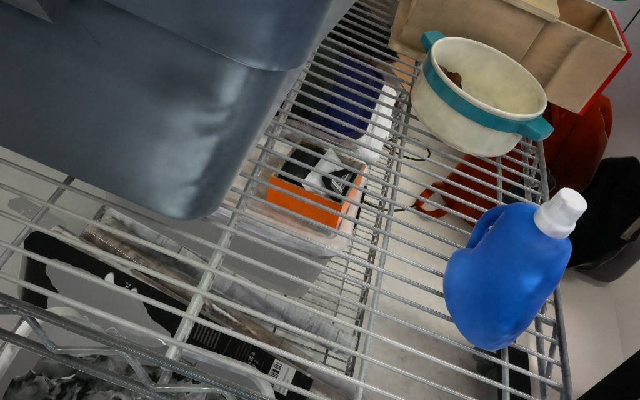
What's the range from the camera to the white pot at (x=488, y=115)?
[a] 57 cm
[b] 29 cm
a

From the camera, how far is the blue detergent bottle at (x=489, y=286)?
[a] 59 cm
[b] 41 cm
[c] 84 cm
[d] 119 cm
b

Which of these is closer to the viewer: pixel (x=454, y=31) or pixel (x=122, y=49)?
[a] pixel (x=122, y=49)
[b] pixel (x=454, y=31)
a

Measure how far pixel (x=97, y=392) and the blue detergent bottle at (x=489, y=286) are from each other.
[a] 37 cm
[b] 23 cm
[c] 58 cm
c

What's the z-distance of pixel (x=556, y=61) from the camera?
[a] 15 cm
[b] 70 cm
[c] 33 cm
b

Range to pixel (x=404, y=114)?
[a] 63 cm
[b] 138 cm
a

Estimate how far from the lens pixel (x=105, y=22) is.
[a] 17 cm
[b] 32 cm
b

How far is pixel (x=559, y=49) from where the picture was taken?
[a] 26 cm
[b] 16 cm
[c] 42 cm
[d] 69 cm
d

